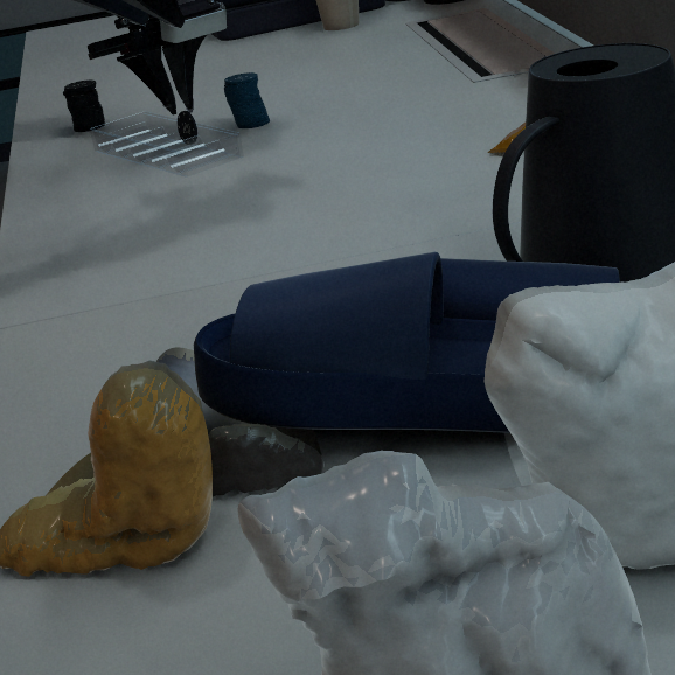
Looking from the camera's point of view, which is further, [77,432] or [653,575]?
[77,432]

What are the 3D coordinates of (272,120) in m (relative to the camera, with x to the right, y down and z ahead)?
(-0.075, -0.251, 1.758)

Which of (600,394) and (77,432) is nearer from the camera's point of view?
(600,394)

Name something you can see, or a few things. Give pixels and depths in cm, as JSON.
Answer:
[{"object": "dark watering can", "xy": [633, 180], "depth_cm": 106.2}, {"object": "clear chip box", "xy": [137, 130], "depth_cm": 177.2}, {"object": "flat rectangular panel", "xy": [480, 33], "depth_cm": 200.7}]

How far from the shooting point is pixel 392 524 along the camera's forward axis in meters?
0.568

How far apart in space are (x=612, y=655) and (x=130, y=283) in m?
0.799

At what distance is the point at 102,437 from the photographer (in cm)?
83.9

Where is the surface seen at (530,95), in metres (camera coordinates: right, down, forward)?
(0.140, -0.176, 1.092)

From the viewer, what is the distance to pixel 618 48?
3.685 feet

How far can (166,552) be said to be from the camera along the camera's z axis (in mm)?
864

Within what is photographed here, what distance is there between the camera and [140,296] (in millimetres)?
1287

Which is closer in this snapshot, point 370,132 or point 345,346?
point 345,346

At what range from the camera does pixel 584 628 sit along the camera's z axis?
1.932 ft

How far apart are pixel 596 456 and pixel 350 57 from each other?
1323 mm

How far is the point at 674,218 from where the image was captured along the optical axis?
107.8 cm

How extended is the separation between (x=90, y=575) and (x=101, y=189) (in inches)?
31.24

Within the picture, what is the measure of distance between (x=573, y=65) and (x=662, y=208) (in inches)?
5.69

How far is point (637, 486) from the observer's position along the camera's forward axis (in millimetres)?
752
